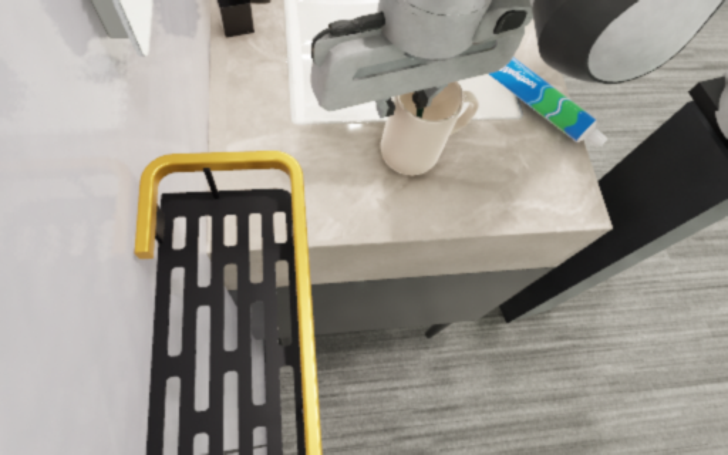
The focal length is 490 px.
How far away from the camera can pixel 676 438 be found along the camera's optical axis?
1.305 meters

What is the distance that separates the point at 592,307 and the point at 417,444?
2.133 ft

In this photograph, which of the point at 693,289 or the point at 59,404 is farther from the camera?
the point at 693,289

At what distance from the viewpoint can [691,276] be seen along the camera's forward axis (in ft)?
4.942

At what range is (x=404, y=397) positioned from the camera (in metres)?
1.270

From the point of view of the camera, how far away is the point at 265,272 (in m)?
0.354

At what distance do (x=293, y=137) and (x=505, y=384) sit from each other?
39.26 inches

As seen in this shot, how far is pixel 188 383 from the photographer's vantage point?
31.9 cm

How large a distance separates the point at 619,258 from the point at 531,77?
41.3 cm

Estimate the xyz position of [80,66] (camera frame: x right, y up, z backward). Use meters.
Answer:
(-0.142, 0.081, -0.244)

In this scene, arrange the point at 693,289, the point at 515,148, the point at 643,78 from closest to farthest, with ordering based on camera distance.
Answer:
the point at 515,148, the point at 693,289, the point at 643,78

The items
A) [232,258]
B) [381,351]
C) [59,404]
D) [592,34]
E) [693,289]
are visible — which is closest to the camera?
[59,404]

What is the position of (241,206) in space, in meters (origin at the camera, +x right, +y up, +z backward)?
(-0.094, 0.016, -0.372)

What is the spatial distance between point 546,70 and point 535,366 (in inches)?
35.54

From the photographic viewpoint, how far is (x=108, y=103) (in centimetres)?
28.0

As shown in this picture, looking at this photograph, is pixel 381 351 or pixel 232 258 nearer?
pixel 232 258

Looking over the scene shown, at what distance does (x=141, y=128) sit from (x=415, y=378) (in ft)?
3.618

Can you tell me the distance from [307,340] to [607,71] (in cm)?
24.7

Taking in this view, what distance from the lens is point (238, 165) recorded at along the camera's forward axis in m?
0.336

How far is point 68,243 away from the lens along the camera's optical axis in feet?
0.725

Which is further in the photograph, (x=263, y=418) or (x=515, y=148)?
(x=515, y=148)

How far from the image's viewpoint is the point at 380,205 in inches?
23.26

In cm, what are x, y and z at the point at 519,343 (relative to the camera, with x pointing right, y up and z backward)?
(43.5, -32.4, -136.1)
